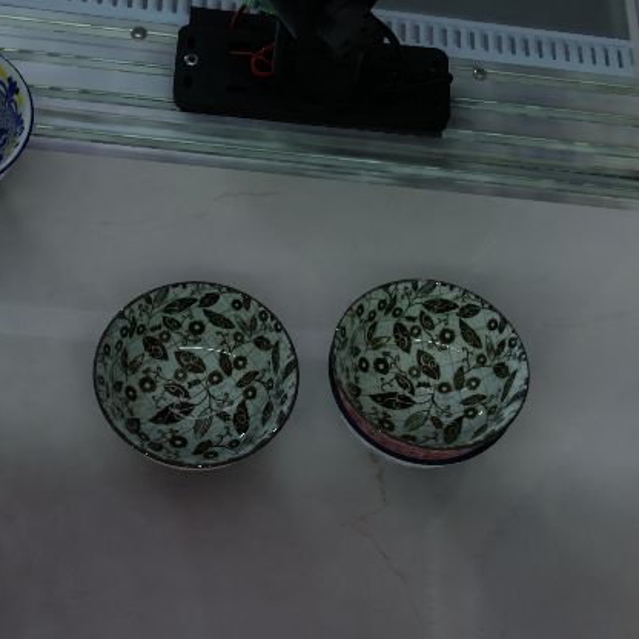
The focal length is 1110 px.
the spot at (507,261) camera distance = 777mm
the spot at (524,412) observed depth = 725mm
nearest pick (the spot at (36,633), the spot at (317,307)) = The spot at (36,633)
camera-to-spot at (421,487) distance = 691mm
the spot at (478,581) depth estimate = 668mm
the spot at (567,157) camera depth = 820mm
